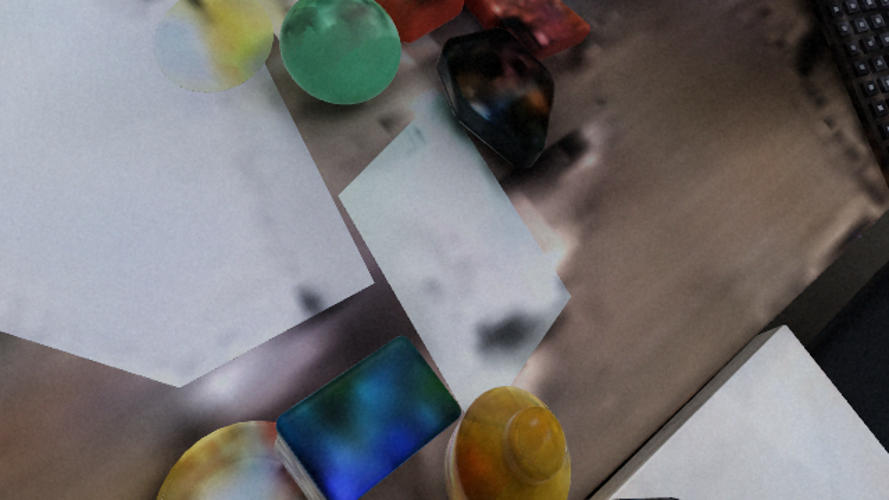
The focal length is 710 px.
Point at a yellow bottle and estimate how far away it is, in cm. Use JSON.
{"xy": [513, 464], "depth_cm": 31.0}
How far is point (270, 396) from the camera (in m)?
0.382
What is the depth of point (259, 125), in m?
0.438
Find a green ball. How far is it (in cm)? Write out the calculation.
Pixel: (346, 67)
Edges: (279, 45), (401, 45)
Size in pixels = 401 − 279 = 122 px
Real size ≈ 7.1 cm
Distance = focal length × real size ÷ size in pixels = 710 × 7.1 ÷ 122 = 41.3 cm
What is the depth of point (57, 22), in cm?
43.1
